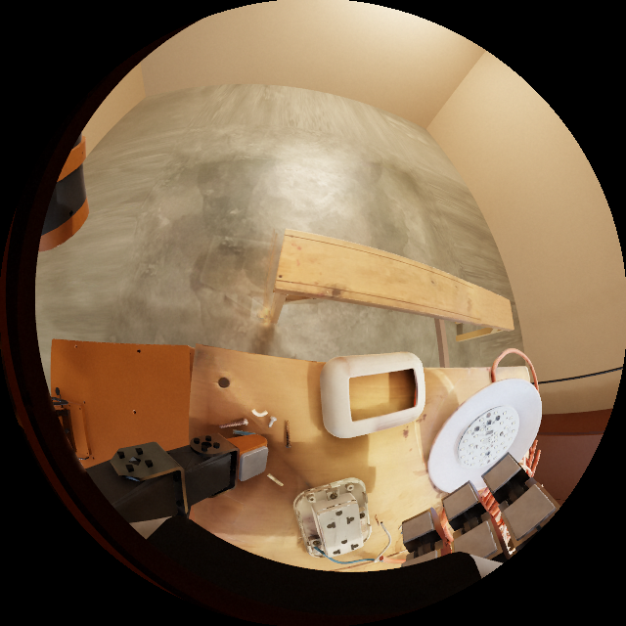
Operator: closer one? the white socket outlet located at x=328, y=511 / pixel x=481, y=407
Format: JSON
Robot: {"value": "white socket outlet located at x=328, y=511"}
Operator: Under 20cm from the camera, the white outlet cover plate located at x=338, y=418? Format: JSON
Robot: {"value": true}
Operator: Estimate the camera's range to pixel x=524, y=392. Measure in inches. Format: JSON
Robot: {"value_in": 5.4}
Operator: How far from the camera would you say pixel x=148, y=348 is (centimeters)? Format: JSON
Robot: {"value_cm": 47.3}
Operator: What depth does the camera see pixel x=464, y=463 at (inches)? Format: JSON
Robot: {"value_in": 6.2}
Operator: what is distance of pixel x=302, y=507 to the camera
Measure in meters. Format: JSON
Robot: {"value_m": 0.130}
